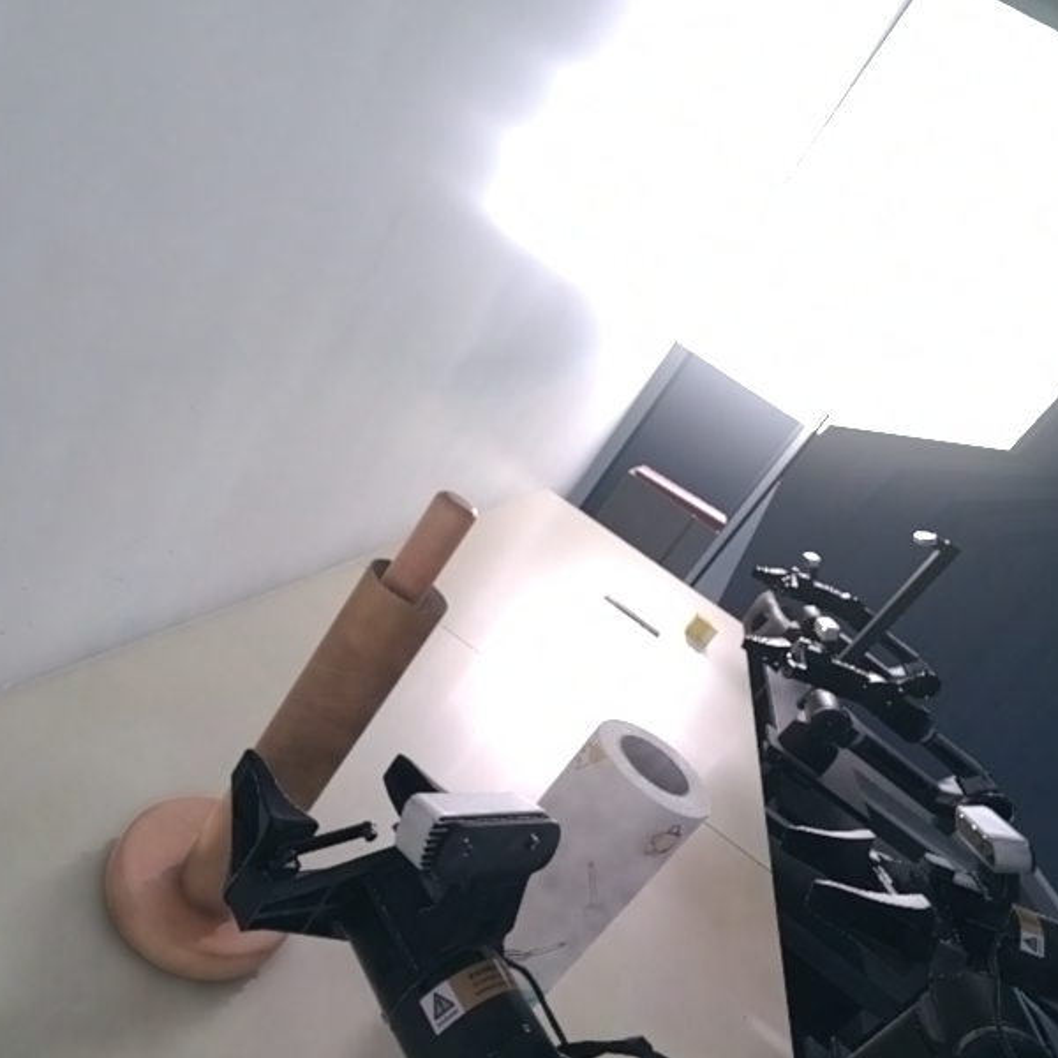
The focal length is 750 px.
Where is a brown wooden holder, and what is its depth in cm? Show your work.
Pixel: (191, 953)
Opposite edges: (142, 813), (229, 978)
Apparent size = sqrt((229 - 142)^2 + (978 - 813)^2) = 187 px
True size ≈ 12.0 cm
Depth = focal length * true size / apparent size = 750 * 12.0 / 187 = 48.1 cm
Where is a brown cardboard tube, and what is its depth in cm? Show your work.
Pixel: (311, 741)
Opposite edges: (310, 659), (381, 707)
Apparent size = sqrt((381 - 310)^2 + (707 - 659)^2) = 86 px
True size ≈ 4.8 cm
Depth = focal length * true size / apparent size = 750 * 4.8 / 86 = 41.9 cm
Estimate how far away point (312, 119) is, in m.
0.455
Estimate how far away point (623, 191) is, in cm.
107.2
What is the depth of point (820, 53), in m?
1.666
